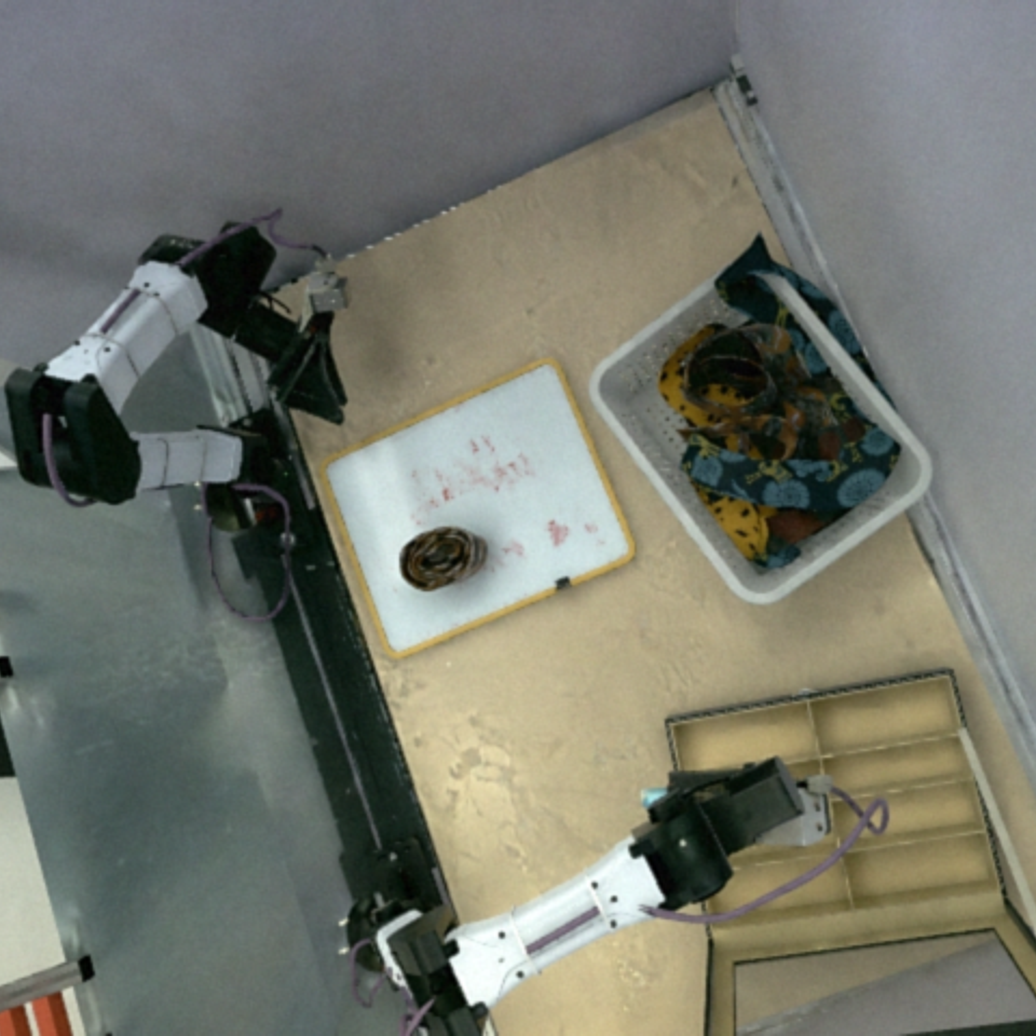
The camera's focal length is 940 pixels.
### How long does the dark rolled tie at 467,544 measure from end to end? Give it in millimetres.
115 mm

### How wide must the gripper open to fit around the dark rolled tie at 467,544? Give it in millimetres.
73 mm

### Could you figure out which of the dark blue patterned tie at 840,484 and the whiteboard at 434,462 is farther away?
the whiteboard

